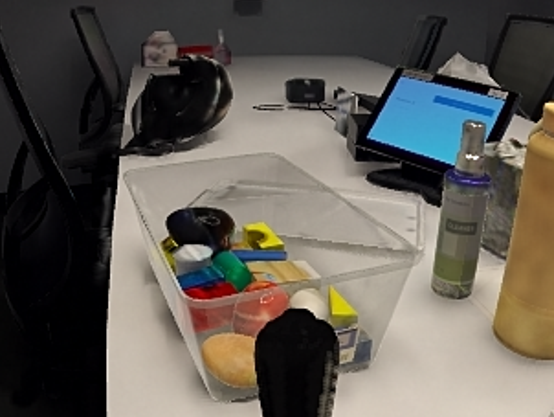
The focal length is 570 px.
Between the black backpack @ (166, 109) and the spray bottle @ (468, 175), the one closer to the camera is the spray bottle.
Of the pair point (120, 383) and the chair @ (63, 252), the one farther out is the chair @ (63, 252).
The camera depth at point (345, 179) is 0.994 m.
Seen from the camera, point (476, 76) lies at a depth of 1.491 m.
